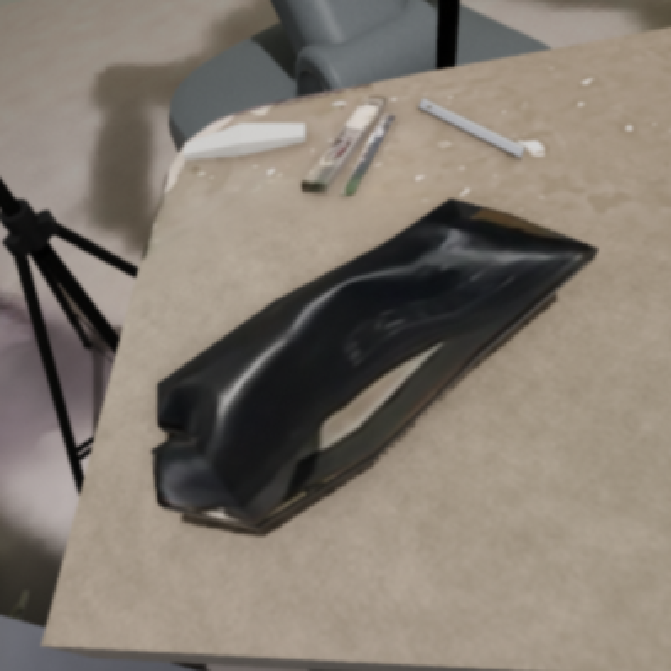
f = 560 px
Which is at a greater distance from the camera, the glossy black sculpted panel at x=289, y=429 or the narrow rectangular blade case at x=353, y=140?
the narrow rectangular blade case
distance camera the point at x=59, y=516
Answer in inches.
roughly 33.1 inches
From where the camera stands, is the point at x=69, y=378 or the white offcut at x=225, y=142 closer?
the white offcut at x=225, y=142
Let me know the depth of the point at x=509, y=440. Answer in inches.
roughly 10.2 inches
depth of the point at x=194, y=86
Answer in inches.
roughly 39.9 inches
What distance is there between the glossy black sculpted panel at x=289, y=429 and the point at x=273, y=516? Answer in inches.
roughly 1.7 inches
